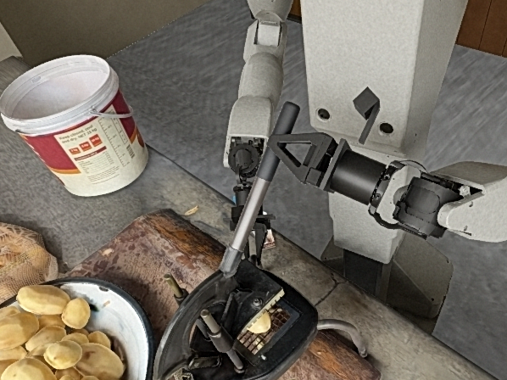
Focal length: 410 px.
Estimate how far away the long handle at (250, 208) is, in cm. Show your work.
True size ≈ 14.2 cm
Edge pixels: (235, 249), (273, 152)
Size in the image = √((273 − 235)² + (249 − 152)²) = 104 px
Depth = focal length × true size / size in the image = 410 × 14.2 / 104 = 56.0 cm
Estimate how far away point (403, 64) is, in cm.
60.7
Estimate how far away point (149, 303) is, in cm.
92.5
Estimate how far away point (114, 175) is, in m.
1.196
